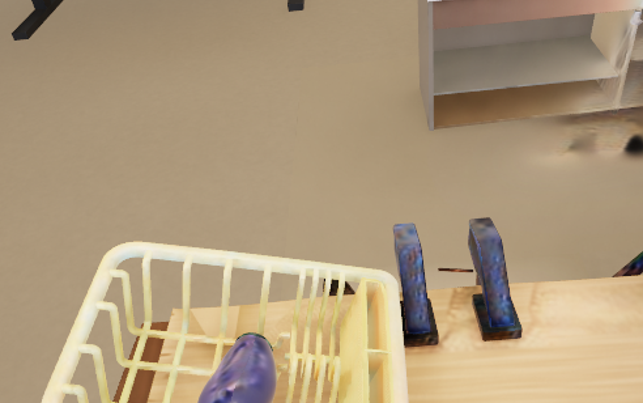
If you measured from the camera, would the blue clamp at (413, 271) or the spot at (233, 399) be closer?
spot at (233, 399)
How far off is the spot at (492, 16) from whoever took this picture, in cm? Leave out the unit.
174.6
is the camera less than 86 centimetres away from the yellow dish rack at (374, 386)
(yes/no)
Yes.
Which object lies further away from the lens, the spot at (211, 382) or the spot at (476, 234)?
spot at (476, 234)
